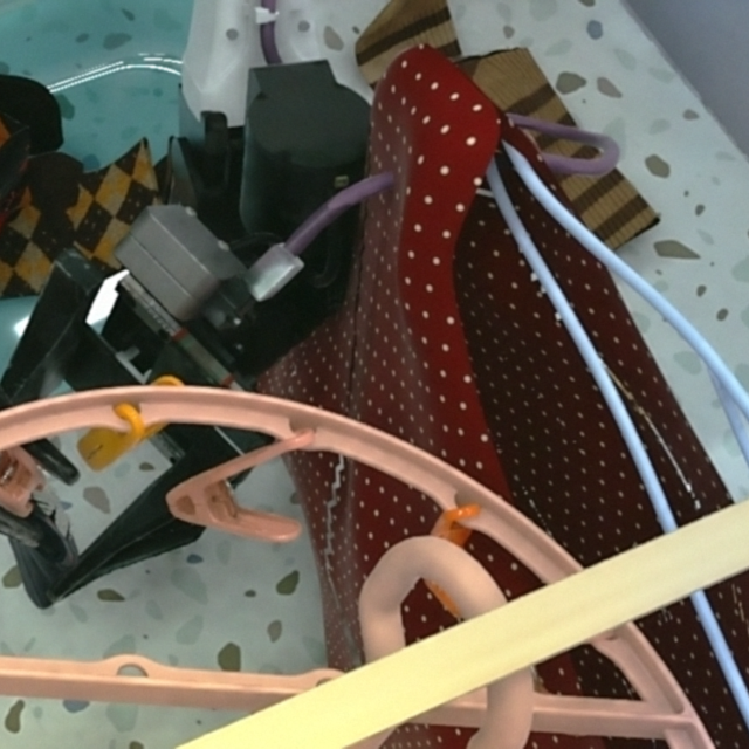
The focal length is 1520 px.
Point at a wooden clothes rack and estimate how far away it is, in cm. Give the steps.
Location: (537, 633)
Edge pixels: (467, 620), (494, 682)
Span in pixels = sqrt((494 - 467)^2 + (682 - 620)^2) = 68 px
Real span: about 1.2 cm
Depth = focal length * real span / span in pixels = 1520 * 1.2 / 68 = 26.8 cm
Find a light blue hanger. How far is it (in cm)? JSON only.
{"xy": [747, 407], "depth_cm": 45.5}
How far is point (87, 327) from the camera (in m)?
0.687
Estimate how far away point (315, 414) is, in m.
0.538
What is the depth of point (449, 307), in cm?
54.8
